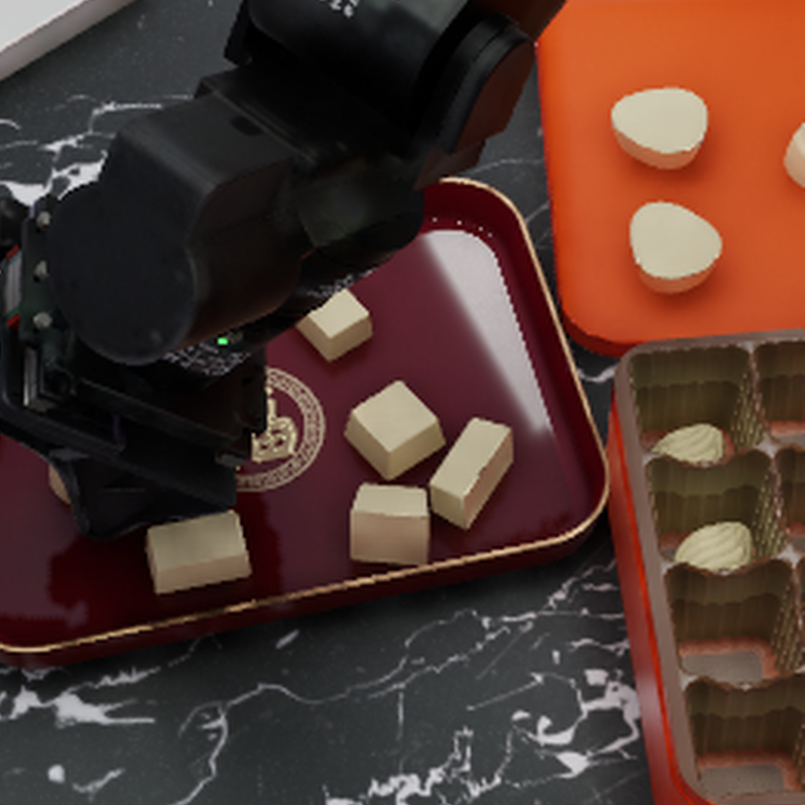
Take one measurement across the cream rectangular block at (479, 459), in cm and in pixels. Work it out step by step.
Real size ≈ 3.9 cm
Edges: (442, 515), (503, 424)
Apparent size = √((503 - 442)² + (515 - 424)²) = 110 px
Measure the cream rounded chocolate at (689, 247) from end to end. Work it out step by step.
Real size ≈ 3.3 cm
Edges: (632, 247), (722, 247)
Apparent size = 722 - 632 = 90 px
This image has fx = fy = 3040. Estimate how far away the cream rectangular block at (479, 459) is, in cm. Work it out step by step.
Distance from the camera = focal length × real size / apparent size = 3040 × 3.9 / 110 = 107.8 cm
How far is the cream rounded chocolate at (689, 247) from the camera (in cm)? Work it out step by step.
Distance from the camera = focal length × real size / apparent size = 3040 × 3.3 / 90 = 111.5 cm
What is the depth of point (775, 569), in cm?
100.7
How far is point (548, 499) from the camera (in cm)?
109.4
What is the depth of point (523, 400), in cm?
111.9
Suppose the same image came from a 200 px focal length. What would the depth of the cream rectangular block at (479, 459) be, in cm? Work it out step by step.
Distance from the camera = focal length × real size / apparent size = 200 × 3.9 / 110 = 7.1 cm
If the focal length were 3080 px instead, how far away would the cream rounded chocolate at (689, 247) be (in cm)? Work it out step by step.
Distance from the camera = focal length × real size / apparent size = 3080 × 3.3 / 90 = 112.9 cm
